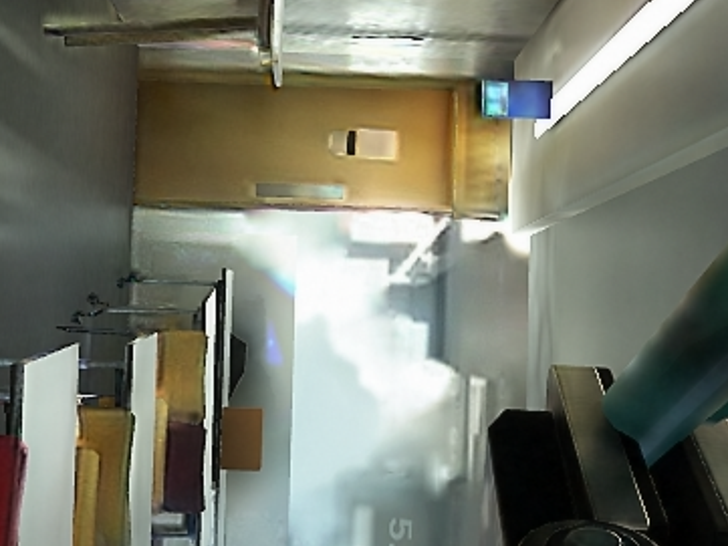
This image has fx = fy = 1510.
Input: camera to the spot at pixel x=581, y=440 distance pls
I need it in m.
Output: 0.143 m
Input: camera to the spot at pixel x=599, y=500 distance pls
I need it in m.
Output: 0.132 m
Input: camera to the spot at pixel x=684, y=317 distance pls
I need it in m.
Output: 0.117 m
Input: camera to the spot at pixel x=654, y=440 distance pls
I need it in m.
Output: 0.142 m
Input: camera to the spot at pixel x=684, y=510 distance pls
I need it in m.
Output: 0.139 m
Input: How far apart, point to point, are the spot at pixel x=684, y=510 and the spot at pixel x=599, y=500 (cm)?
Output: 1.2 cm
